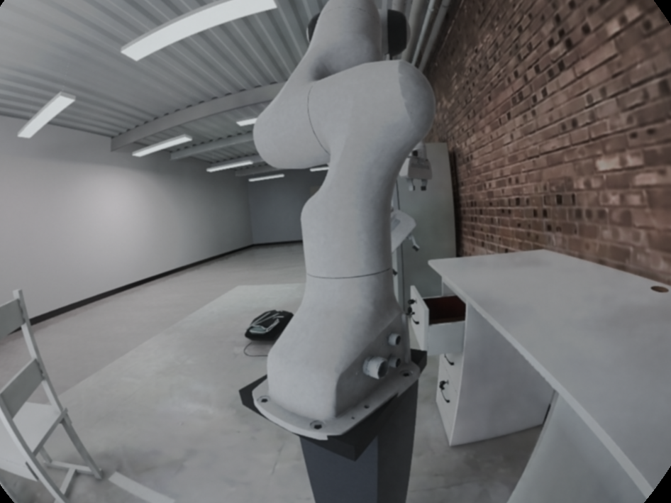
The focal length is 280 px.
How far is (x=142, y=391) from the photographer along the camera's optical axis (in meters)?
1.328

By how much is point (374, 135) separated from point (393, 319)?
204 mm

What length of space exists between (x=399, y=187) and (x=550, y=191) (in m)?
1.410

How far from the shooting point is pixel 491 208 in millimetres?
1677

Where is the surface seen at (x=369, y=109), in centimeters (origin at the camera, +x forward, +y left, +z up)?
(25.2, -3.4, 14.0)

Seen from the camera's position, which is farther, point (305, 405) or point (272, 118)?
point (272, 118)

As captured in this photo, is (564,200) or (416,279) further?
(416,279)

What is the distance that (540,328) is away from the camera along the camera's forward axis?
406mm

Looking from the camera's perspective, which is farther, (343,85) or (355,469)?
(355,469)

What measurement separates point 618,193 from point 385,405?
99.0cm

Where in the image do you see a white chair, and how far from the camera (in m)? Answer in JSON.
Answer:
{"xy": [20, 318], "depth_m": 0.477}

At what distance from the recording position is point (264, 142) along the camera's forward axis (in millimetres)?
343

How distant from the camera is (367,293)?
0.304 m

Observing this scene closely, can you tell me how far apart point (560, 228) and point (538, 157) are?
35.7 centimetres

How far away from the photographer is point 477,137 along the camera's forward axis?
1703mm

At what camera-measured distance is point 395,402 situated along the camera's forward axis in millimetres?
284

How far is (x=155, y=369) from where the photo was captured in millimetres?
1620

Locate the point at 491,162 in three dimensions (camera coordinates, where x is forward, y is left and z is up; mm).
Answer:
(1568, -1016, 570)
